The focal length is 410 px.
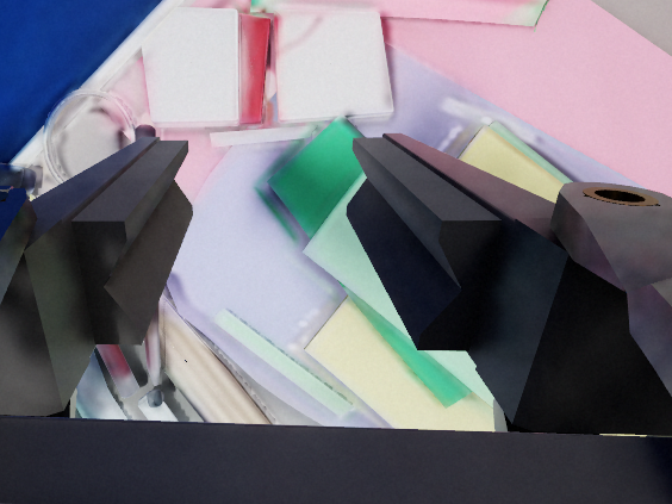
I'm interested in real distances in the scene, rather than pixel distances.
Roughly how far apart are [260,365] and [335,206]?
90 millimetres

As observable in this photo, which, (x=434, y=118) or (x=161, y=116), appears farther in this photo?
(x=434, y=118)

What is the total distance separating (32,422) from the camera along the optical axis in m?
0.02

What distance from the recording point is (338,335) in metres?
0.21

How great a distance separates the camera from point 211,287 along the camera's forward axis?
0.685 feet

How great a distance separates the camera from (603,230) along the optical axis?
0.143ft

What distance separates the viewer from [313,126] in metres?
0.22

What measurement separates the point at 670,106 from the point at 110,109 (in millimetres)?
290

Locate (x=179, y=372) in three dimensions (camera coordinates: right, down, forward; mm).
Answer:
(-84, 63, 205)

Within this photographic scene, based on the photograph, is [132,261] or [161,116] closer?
[132,261]

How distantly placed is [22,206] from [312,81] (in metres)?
0.20

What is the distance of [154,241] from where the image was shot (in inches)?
2.97

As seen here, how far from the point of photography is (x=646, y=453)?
0.03m

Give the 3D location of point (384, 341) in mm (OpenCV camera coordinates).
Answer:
(18, 43, 218)

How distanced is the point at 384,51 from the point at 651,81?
0.443 feet

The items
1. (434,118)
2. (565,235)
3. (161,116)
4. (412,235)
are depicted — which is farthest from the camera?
(434,118)

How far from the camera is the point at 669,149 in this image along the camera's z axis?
0.25m
